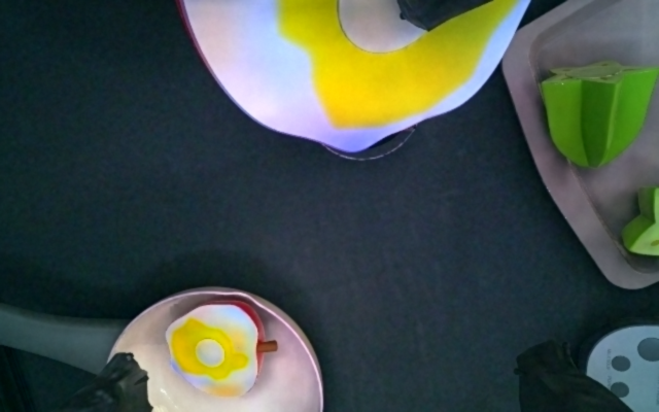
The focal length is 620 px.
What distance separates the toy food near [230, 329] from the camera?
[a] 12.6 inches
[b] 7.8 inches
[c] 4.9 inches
[a] 12.6 inches
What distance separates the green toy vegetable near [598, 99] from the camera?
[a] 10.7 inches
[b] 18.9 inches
[a] 10.7 inches
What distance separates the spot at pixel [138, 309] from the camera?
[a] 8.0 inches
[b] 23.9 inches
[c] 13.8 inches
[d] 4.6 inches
[c] 13.8 inches
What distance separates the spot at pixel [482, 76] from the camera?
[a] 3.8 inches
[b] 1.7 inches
[a] 3.8 inches
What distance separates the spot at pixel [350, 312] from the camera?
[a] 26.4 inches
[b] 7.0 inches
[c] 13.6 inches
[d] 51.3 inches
[c] 13.6 inches
